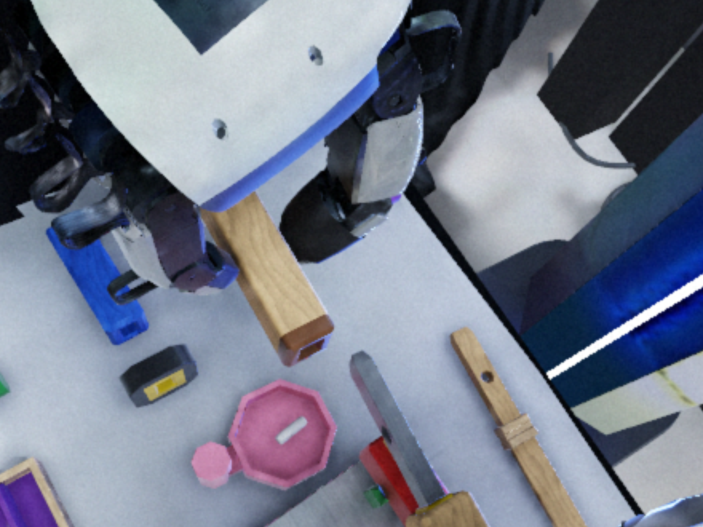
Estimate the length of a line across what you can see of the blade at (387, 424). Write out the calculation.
True size ≈ 6.5 cm
Opposite edges: (350, 361), (436, 506)
Apparent size = √((436 − 350)² + (506 − 361)²) = 169 px
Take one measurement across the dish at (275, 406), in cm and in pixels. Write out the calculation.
True size ≈ 8.2 cm
Opposite edges: (196, 477), (328, 410)
Apparent size = √((328 − 196)² + (477 − 410)²) = 148 px
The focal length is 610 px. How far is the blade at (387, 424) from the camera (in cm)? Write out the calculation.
Distance from the camera = focal length × true size / apparent size = 610 × 6.5 / 169 = 23.5 cm
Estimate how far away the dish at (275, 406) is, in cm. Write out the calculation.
Distance from the camera = focal length × true size / apparent size = 610 × 8.2 / 148 = 33.8 cm
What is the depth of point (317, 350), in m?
0.27
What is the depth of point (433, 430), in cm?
37.2
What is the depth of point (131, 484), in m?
0.33
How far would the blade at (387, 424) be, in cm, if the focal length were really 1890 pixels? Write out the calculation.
Distance from the camera = focal length × true size / apparent size = 1890 × 6.5 / 169 = 72.7 cm
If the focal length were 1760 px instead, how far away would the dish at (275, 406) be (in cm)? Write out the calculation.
Distance from the camera = focal length × true size / apparent size = 1760 × 8.2 / 148 = 97.5 cm
